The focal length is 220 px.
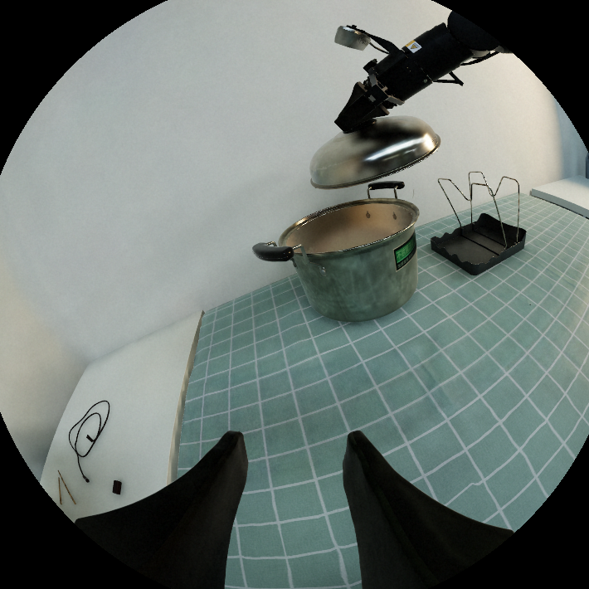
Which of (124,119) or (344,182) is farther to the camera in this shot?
(124,119)

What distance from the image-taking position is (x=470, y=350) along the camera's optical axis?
0.667 feet

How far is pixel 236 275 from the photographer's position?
0.511 metres

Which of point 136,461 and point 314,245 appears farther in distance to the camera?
point 314,245

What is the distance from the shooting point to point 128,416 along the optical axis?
301 mm

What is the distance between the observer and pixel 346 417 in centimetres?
21.0

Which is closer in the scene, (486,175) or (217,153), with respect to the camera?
(217,153)

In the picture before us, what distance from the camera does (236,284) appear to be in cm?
52.3

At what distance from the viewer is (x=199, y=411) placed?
27.7cm

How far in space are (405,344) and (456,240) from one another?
0.310m

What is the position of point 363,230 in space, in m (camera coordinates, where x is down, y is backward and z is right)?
(-0.132, -0.426, 0.141)

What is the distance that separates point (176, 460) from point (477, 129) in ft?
3.425

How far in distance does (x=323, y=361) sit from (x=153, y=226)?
45.3 centimetres

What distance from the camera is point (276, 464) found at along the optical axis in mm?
187

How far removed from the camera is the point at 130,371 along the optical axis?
1.399 feet

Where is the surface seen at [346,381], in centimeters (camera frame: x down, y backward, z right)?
(10.4, -24.8, 6.2)

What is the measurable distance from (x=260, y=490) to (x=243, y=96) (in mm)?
621
